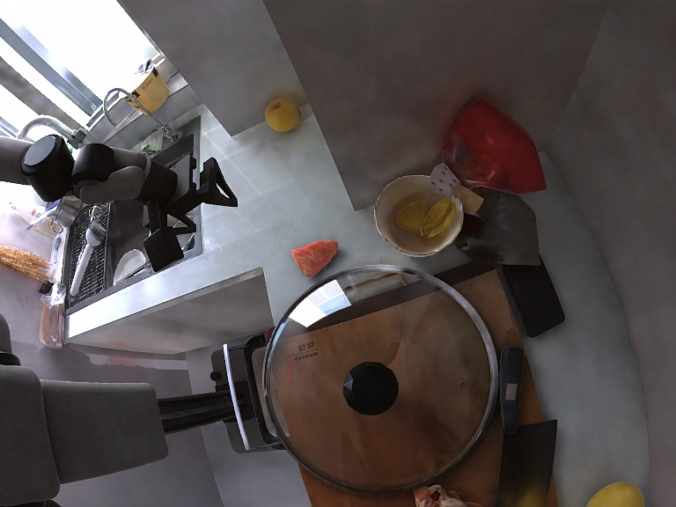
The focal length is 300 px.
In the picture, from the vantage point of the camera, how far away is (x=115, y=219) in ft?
2.973

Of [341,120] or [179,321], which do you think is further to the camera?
[179,321]

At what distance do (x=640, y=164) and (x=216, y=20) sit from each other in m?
0.707

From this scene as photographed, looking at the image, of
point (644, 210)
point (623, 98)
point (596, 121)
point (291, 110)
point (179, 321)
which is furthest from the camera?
point (179, 321)

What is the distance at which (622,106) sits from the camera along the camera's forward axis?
0.237 m

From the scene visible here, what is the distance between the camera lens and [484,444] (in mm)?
334

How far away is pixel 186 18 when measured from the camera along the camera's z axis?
364 mm

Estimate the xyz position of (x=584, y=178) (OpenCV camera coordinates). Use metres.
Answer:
(0.425, -0.130, 0.382)

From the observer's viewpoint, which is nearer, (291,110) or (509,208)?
(509,208)

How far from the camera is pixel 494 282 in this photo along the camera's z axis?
16.01 inches

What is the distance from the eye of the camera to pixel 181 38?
395mm

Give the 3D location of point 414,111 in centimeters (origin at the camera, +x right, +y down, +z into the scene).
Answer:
(9.2, -17.3, 32.8)

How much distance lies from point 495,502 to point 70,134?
1.227m

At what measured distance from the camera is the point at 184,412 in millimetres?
679

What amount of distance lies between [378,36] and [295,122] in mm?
403

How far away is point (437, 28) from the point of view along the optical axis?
0.222m

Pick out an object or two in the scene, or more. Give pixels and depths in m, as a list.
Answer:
- white bowl [421, 209]: 0.448 m
- black rectangular slab [535, 297]: 0.394 m
- glass pot lid [368, 390]: 0.335 m
- cleaver [532, 464]: 0.300 m
- red plastic bag [467, 153]: 0.352 m

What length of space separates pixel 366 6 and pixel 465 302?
1.240ft
